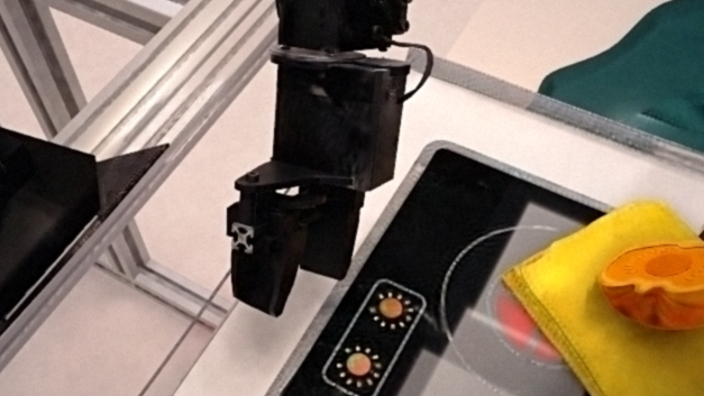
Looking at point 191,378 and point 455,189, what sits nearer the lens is point 191,378.
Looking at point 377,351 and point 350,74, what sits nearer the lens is point 350,74.
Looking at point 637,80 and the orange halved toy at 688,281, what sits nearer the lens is the orange halved toy at 688,281.
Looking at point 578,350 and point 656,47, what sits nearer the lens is point 578,350.
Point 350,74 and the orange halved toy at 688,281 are 18.3 centimetres apart.
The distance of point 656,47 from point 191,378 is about 97.2 centimetres.
